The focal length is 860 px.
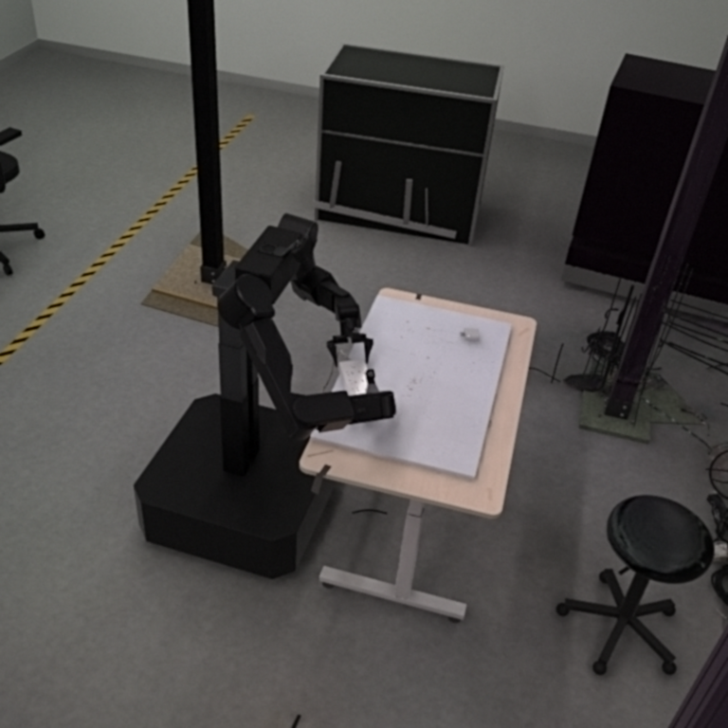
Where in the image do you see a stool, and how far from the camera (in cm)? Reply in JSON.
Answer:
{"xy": [636, 529], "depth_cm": 261.9}

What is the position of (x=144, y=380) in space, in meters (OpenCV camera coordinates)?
(-0.970, 0.073, 3.791)

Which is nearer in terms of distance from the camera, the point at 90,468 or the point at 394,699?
the point at 394,699

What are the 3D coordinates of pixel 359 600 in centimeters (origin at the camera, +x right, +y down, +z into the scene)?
(-1.5, 82.1, 297.8)

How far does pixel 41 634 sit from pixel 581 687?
176.3 centimetres

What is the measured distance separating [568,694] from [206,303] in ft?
8.075

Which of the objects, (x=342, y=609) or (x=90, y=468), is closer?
(x=342, y=609)

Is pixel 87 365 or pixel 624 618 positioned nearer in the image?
pixel 624 618

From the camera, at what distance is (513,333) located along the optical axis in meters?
3.067

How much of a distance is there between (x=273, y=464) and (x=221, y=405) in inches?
14.31

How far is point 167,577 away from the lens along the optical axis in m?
2.996

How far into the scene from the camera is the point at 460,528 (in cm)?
326.1

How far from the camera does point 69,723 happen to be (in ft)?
8.425

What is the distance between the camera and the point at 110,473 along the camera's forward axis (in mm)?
3353

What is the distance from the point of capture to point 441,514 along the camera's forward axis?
10.859ft

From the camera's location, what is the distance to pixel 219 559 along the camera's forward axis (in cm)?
299.0

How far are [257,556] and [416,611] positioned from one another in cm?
58.1

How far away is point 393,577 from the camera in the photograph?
306.3 cm
